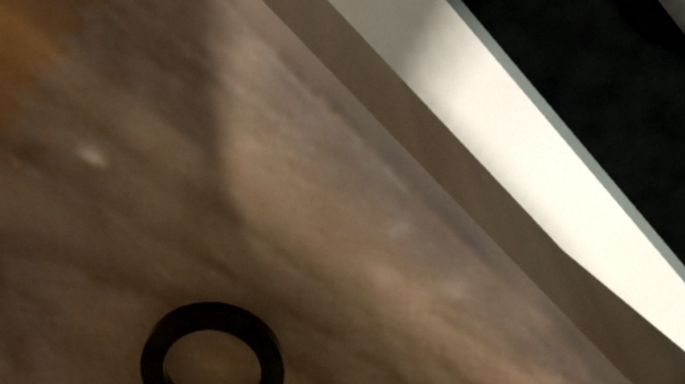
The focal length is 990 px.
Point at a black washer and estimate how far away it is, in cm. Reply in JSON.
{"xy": [272, 351], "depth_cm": 13.3}
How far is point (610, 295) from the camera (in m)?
0.163
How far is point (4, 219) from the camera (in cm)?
13.1
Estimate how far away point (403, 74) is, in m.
0.907
